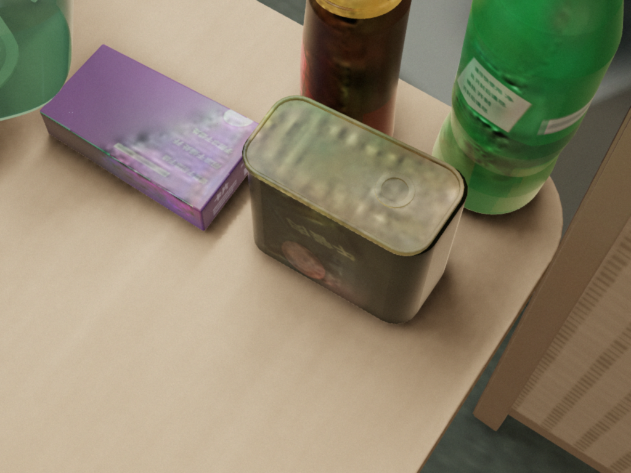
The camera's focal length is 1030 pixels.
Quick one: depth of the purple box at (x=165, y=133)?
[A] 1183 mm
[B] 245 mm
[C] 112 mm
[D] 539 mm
D
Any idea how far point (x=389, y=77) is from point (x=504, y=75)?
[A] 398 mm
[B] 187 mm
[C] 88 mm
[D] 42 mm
C
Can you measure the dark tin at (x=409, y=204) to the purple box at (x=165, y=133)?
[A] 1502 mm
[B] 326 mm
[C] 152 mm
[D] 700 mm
C
